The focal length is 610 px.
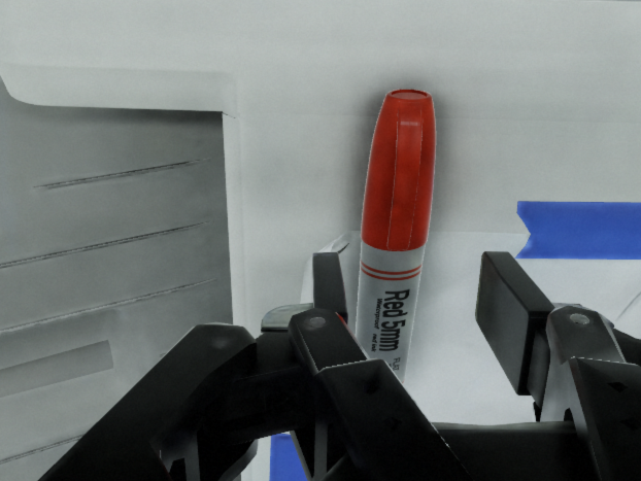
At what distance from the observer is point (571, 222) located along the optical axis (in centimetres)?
21.7

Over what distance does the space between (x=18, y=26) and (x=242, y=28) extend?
0.07 metres

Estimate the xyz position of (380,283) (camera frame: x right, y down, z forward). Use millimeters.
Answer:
(21, 15, 210)

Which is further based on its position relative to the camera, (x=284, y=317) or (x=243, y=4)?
(x=243, y=4)

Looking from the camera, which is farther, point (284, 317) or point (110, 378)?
point (110, 378)

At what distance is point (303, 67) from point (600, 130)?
0.319 feet

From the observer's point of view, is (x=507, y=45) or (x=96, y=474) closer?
(x=96, y=474)

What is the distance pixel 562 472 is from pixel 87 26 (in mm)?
163

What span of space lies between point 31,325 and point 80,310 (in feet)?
0.08

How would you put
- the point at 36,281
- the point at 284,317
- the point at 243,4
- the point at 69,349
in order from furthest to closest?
the point at 69,349 → the point at 36,281 → the point at 243,4 → the point at 284,317

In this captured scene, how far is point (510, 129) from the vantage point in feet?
0.65

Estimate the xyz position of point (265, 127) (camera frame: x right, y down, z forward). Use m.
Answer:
(-0.018, -0.036, 0.194)

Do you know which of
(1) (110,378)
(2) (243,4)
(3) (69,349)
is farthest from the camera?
(1) (110,378)

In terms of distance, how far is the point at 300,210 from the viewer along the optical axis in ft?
0.69

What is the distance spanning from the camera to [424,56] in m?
0.18

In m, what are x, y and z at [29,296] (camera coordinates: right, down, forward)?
(-0.142, 0.027, 0.298)

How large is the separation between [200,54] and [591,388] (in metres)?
0.14

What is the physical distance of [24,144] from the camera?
0.852 ft

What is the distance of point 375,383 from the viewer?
0.10 m

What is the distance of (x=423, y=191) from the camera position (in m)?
0.19

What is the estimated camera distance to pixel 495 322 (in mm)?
158

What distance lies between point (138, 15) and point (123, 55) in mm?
13

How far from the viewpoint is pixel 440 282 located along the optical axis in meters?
0.23
